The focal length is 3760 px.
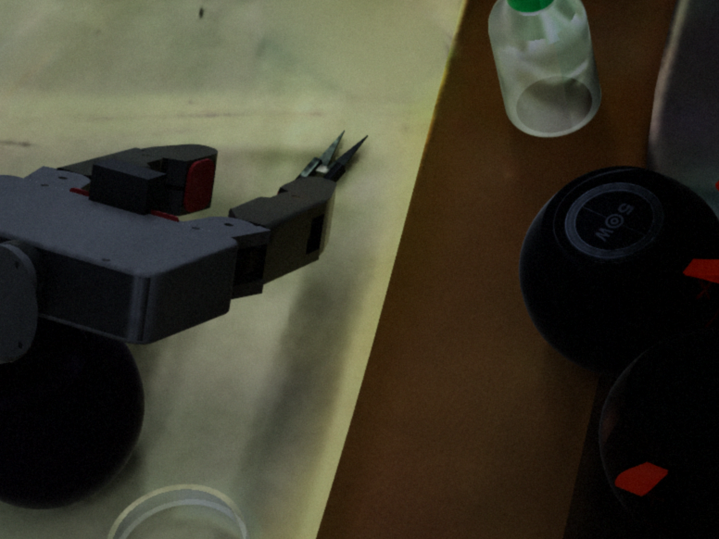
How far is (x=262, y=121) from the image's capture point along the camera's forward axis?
2.580 metres

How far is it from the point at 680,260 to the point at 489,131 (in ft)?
0.863

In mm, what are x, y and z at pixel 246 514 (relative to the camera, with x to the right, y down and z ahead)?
(-71, 154, 2361)

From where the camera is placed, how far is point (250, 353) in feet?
8.028

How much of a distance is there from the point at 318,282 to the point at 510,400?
0.179 m

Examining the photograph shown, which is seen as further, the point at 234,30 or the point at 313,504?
the point at 234,30

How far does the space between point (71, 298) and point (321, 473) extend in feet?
0.799

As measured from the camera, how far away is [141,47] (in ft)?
8.688

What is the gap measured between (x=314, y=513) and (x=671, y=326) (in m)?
0.253

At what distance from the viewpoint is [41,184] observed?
2336mm

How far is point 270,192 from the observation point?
2536mm

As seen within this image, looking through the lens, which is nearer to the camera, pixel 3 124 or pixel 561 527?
pixel 561 527

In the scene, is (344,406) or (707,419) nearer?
(707,419)

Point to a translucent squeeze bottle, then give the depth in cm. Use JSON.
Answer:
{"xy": [548, 86], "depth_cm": 246.3}

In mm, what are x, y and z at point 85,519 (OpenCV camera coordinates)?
(-173, 158, 2382)

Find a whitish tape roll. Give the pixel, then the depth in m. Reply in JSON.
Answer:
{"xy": [177, 496], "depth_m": 2.368}

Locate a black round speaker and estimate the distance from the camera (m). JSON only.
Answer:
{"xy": [607, 244], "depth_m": 2.309}

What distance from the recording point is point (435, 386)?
7.831 ft

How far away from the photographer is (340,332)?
244.4 centimetres

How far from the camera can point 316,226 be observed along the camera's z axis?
2.414 metres
